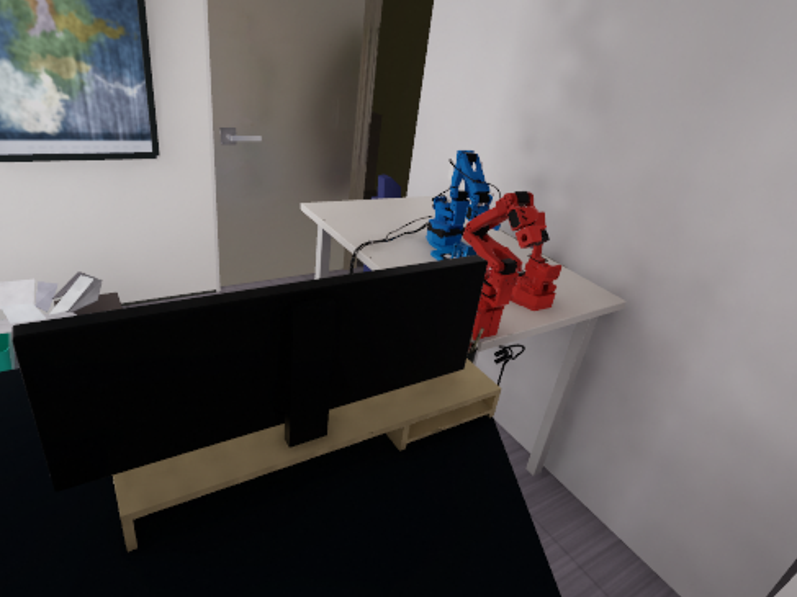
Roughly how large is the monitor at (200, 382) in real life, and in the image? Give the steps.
True span ~ 61.0 cm
Edges: (31, 408), (470, 341)
Span in the image = sqrt((470 - 31)**2 + (408 - 341)**2) = 444 px
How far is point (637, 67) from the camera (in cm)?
133.5
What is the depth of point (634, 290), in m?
1.446
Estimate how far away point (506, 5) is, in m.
1.690
